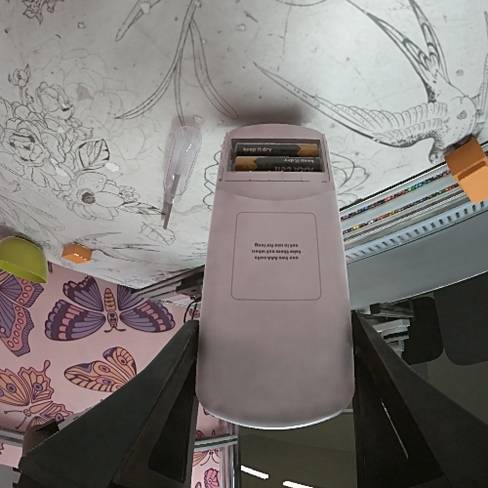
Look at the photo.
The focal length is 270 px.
(1) Horizontally speaking, is the lime green bowl @ 28,267 right of the tool tip?
Solution: No
(2) Does the screwdriver @ 175,182 sit on the left-hand side of the gripper in this picture?
Solution: Yes
(3) how far in front of the tool tip is the lime green bowl @ 28,267, along the approach
Solution: About 14.0 centimetres
(4) Would you need to slide right to line up with the orange block @ 481,183?
Solution: Yes
(5) distance from fingertips to the battery @ 264,148?
Solution: About 8.8 centimetres
(6) Is the screwdriver @ 175,182 beyond where the jaws end up after a 4 centimetres advance along their pointing direction?
Solution: Yes
